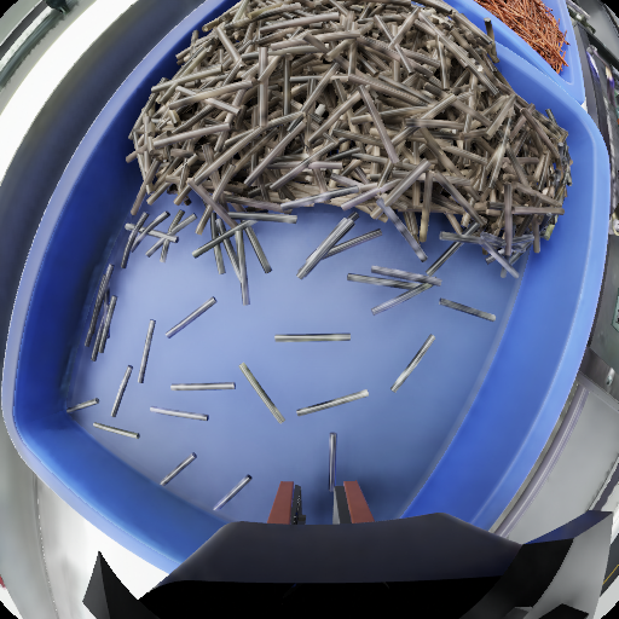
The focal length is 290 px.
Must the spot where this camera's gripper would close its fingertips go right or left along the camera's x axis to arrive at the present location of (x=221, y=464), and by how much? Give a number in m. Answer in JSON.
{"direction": "left", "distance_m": 0.035}

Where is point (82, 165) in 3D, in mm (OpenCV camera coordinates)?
(-73, -47, 66)

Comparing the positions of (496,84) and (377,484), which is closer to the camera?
(496,84)

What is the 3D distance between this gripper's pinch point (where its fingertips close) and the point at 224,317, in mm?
73

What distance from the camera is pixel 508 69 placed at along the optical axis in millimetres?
68

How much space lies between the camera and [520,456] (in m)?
0.063

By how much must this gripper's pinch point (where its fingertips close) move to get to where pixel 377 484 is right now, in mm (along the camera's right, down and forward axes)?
(22, -3, 13)

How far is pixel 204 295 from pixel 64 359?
6.9 centimetres

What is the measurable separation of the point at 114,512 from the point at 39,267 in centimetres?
8.8

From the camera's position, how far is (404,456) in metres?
0.093

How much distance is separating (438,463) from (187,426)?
9.3cm

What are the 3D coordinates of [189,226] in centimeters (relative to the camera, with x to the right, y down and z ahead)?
(-4.2, -2.9, 9.4)

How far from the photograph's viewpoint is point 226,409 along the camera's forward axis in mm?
94

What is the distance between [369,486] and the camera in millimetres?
93

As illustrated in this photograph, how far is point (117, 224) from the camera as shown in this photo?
0.091 meters

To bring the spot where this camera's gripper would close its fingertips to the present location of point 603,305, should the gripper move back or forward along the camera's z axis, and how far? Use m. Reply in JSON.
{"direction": "forward", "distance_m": 0.023}

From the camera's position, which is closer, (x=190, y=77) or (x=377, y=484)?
(x=190, y=77)

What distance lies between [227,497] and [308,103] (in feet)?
0.431

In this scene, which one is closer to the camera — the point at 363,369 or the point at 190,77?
the point at 190,77

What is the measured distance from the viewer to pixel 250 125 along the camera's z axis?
2.88 inches

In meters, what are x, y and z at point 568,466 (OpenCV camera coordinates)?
(0.248, 0.150, 0.173)

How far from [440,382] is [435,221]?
0.184ft

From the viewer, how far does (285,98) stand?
65mm

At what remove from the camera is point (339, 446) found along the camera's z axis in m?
0.093

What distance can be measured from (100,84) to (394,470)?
0.181 metres
